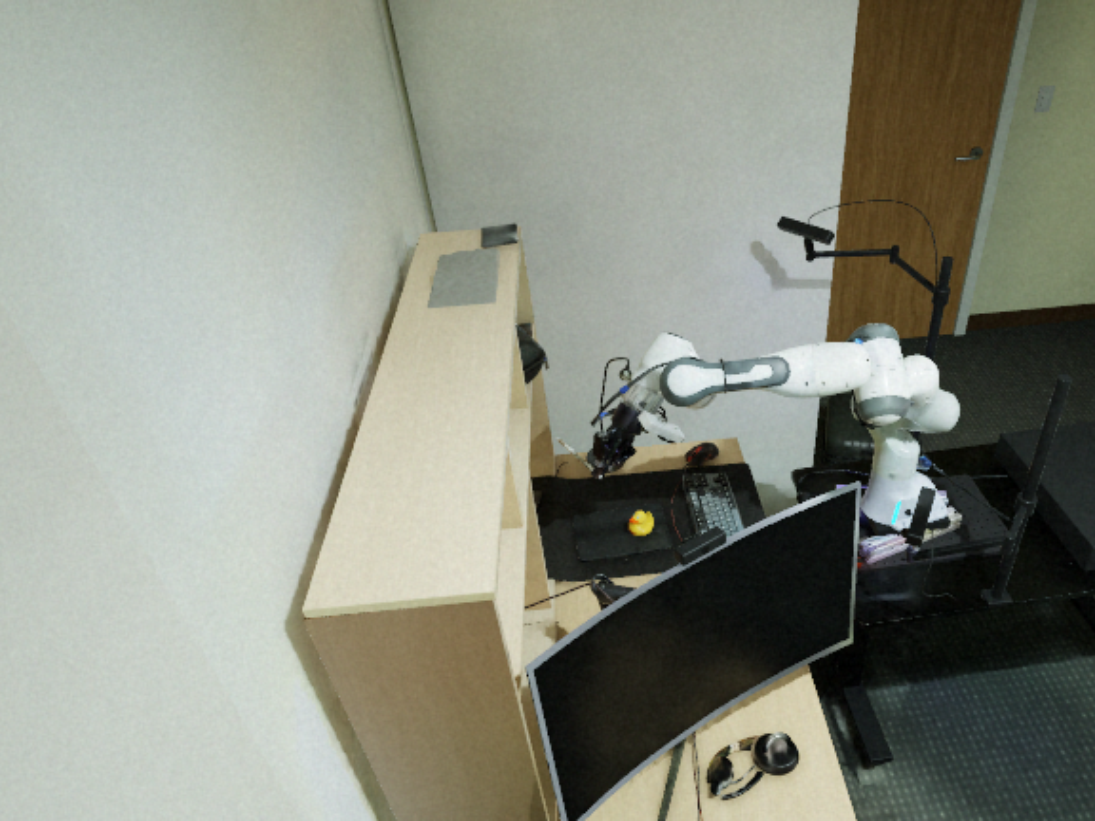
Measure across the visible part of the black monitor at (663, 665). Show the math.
Actual span ≈ 76.1 cm
Endpoints: (549, 774), (858, 480)
Apparent span = √((858 - 549)² + (774 - 480)²) = 427 px
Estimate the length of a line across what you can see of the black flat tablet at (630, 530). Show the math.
Actual span ≈ 25.1 cm
Endpoints: (576, 539), (666, 525)
Apparent span = √((666 - 576)² + (539 - 525)²) = 91 px
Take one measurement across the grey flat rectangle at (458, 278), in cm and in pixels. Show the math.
Actual span ≈ 14.3 cm
Endpoints: (433, 278), (497, 278)
Apparent span = 497 - 433 = 64 px
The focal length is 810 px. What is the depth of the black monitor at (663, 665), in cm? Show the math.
Depth = focal length × actual span / apparent span = 810 × 76.1 / 427 = 144.4 cm
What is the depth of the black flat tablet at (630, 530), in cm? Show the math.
Depth = focal length × actual span / apparent span = 810 × 25.1 / 91 = 223.4 cm
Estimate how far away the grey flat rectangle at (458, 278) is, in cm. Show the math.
Depth = focal length × actual span / apparent span = 810 × 14.3 / 64 = 181.0 cm
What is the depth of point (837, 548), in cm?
161.0
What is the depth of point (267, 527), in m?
1.08
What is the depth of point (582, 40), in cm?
216.8
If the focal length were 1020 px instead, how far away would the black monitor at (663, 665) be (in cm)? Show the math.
Depth = focal length × actual span / apparent span = 1020 × 76.1 / 427 = 181.8 cm
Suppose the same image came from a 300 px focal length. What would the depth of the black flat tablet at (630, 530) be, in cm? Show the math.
Depth = focal length × actual span / apparent span = 300 × 25.1 / 91 = 82.7 cm
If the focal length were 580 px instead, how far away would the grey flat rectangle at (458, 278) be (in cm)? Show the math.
Depth = focal length × actual span / apparent span = 580 × 14.3 / 64 = 129.6 cm
